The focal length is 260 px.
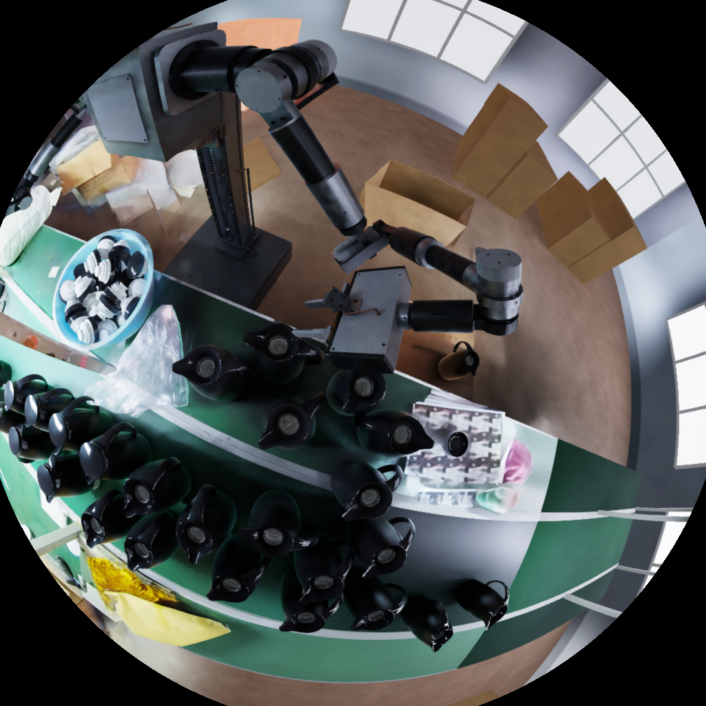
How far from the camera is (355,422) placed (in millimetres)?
532

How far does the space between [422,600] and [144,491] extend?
0.842 meters

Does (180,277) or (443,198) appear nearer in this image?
(180,277)

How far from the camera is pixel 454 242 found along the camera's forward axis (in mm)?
1364

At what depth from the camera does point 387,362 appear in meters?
0.307

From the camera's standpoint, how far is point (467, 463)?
0.673 meters

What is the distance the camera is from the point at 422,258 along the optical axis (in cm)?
36.7

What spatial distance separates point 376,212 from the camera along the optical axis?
1.283 metres

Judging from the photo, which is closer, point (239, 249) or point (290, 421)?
point (290, 421)

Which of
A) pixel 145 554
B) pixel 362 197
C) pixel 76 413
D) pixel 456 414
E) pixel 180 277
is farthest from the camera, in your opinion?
pixel 362 197

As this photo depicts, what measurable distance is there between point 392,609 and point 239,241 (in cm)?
139.4

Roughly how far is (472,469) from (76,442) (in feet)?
3.527

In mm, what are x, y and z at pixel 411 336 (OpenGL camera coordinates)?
(271, 78, -1163)

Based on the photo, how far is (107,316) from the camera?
0.455 meters

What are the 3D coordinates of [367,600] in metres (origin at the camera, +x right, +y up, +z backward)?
(0.035, -0.578, -0.404)

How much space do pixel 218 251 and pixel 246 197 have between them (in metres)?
0.314

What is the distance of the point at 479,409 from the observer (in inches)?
29.40
